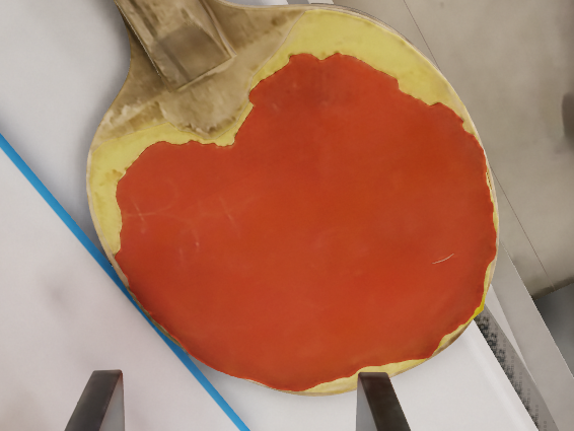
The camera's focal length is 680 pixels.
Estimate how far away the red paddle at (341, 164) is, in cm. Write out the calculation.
Physical span: about 14.9 cm
Edges: (86, 174), (487, 159)
Span in the image = sqrt((487 - 86)^2 + (174 - 159)^2) = 401 px
Depth = focal length * physical span / span in the image = 680 * 14.9 / 401 = 25.3 cm
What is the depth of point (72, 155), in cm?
27.2
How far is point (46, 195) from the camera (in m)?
0.274
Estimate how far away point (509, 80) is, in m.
1.099
